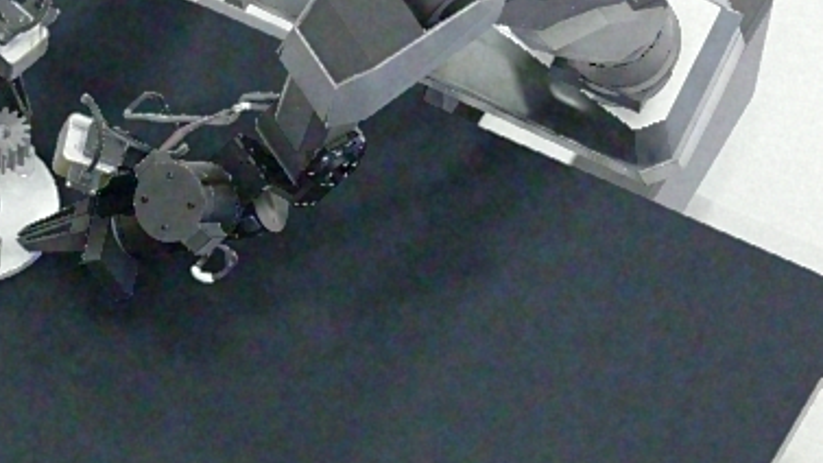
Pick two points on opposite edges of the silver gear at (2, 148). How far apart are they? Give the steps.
True size ~ 4.8 cm
Endpoints: (2, 109), (2, 174)
Size in pixels = 174 - 109 = 65 px
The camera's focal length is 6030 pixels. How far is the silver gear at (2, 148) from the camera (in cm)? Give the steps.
Distance = focal length * true size / size in pixels = 6030 * 4.8 / 65 = 445.3 cm
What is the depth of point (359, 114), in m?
4.19
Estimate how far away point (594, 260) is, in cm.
445.1
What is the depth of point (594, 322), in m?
4.42
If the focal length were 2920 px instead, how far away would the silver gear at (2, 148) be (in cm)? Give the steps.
Distance = focal length * true size / size in pixels = 2920 * 4.8 / 65 = 215.6 cm
